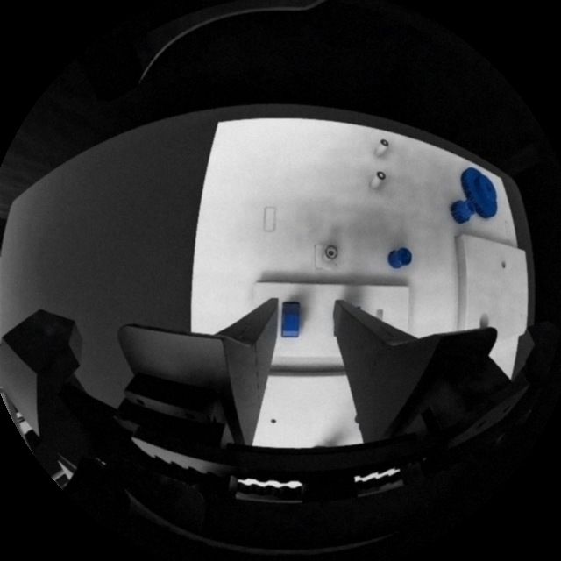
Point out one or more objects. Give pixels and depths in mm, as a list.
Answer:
- large blue gear (479, 193): 136 mm
- small blue gear (463, 209): 133 mm
- blue block (292, 323): 121 mm
- blue stepped cylinder (403, 252): 134 mm

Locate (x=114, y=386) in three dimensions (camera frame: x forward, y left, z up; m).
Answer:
(0.151, 0.176, -0.112)

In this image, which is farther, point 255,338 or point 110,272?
point 110,272

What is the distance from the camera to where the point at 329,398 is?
133 mm

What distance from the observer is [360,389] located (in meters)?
0.070

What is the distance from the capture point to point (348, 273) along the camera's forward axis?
14.7 centimetres

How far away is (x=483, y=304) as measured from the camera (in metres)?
0.128

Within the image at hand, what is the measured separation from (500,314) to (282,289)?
226 mm

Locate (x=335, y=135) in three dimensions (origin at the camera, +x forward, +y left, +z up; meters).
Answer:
(0.157, -0.051, 0.135)

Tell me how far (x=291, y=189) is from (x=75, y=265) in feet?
0.846

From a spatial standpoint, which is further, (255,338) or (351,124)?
(351,124)

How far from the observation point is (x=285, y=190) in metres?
0.153

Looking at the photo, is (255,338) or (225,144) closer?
(255,338)

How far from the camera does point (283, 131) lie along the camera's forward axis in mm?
158

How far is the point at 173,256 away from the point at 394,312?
0.588 ft

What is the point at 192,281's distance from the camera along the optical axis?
0.491 feet

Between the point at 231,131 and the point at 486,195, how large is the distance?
27.1 cm

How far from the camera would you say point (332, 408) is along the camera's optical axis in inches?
5.19
